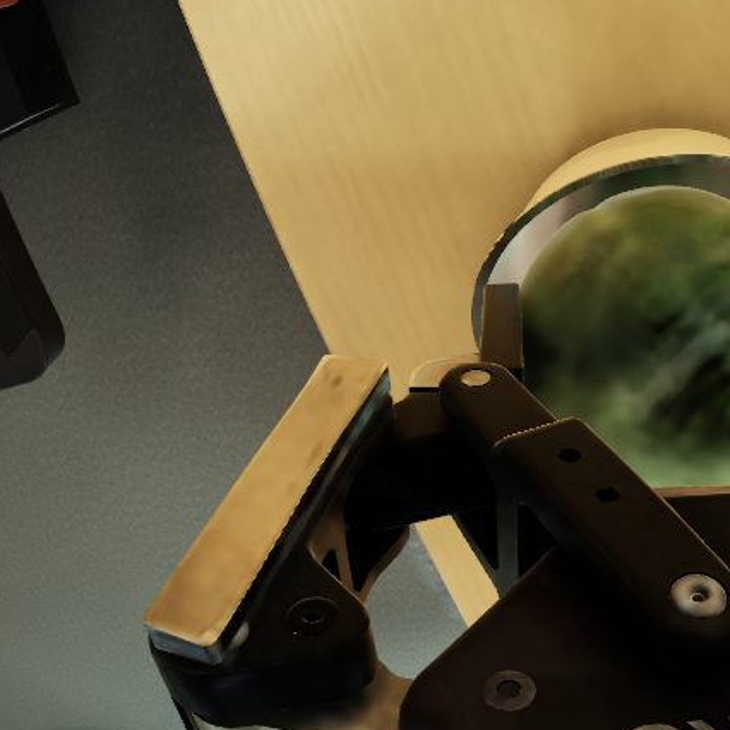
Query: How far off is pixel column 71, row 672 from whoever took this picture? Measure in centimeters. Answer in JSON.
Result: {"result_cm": 167}
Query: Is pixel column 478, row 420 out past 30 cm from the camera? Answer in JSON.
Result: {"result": false}
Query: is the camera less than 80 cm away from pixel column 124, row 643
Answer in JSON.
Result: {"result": false}
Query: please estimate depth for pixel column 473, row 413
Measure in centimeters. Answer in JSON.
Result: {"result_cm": 11}
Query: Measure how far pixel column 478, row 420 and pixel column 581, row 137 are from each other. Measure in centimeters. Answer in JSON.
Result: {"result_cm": 13}
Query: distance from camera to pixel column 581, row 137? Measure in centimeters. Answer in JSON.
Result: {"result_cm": 21}
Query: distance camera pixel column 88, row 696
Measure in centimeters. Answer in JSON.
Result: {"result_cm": 171}
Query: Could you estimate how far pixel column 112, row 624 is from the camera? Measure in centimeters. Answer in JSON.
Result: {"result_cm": 154}
